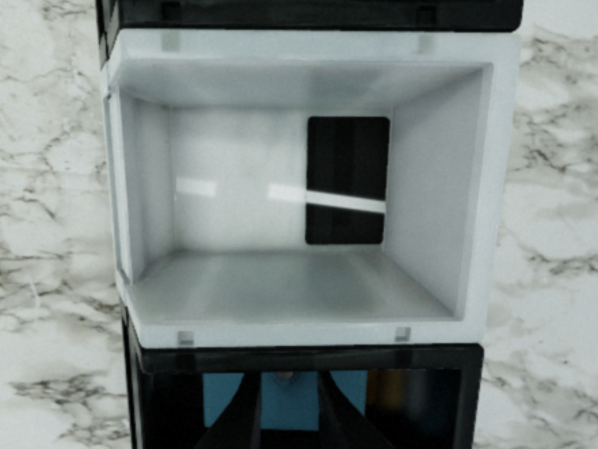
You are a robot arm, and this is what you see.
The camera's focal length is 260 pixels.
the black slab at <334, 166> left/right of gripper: right
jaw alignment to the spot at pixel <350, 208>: 44 mm right; 103 mm up
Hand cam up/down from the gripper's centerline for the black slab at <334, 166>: up
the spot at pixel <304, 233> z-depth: 178 mm
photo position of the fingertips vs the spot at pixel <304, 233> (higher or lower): lower
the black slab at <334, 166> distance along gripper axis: 16 mm
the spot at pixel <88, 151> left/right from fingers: 132 mm left
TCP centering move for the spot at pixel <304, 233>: 13 mm right; 85 mm up
